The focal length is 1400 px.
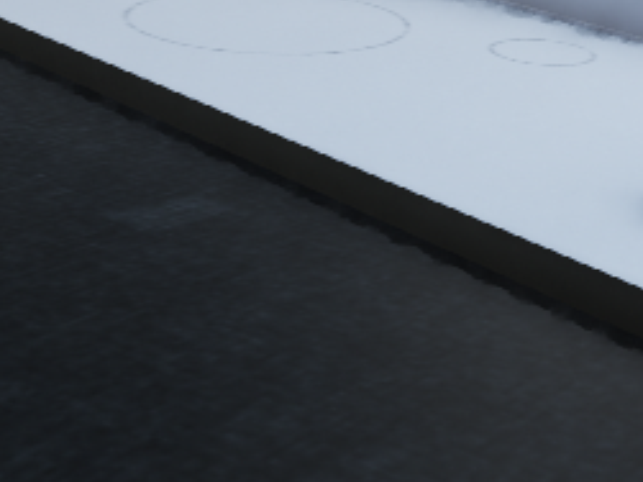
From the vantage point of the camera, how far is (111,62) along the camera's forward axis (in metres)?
0.273

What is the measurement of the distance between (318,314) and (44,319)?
0.034m

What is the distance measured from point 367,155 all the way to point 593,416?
7.7 cm

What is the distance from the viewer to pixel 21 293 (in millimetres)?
189

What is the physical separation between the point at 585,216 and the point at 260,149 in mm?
62

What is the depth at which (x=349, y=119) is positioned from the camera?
9.64 inches

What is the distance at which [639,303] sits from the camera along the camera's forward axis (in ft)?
0.592

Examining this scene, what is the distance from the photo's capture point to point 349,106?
25.2cm

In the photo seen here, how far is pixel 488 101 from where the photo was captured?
259 mm

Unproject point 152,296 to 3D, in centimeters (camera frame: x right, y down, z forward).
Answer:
(-2.2, 0.7, 19.0)

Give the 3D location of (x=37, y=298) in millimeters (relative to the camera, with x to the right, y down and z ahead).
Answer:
(-36, 7, 188)

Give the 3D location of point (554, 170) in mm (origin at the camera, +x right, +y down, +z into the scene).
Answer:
(37, -11, 223)

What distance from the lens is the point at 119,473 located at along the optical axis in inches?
5.86

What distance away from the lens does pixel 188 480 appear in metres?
0.148

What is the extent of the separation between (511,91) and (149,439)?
133 millimetres

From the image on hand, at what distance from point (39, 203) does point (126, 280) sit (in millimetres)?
33

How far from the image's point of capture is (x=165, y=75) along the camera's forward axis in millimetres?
266
